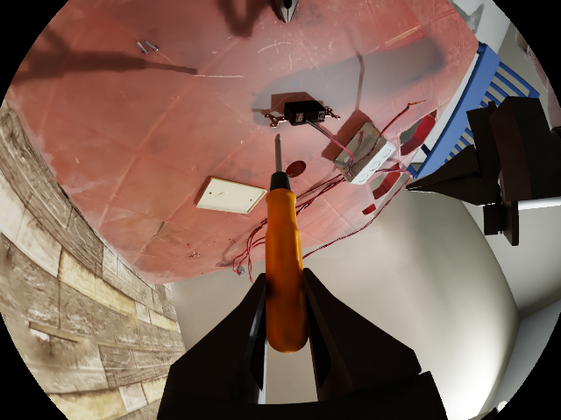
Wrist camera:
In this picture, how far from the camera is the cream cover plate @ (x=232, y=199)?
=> ~36.7 centimeters
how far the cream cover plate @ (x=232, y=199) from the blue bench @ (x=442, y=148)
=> ~167.9 centimeters
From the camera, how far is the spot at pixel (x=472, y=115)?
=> ~9.0 centimeters
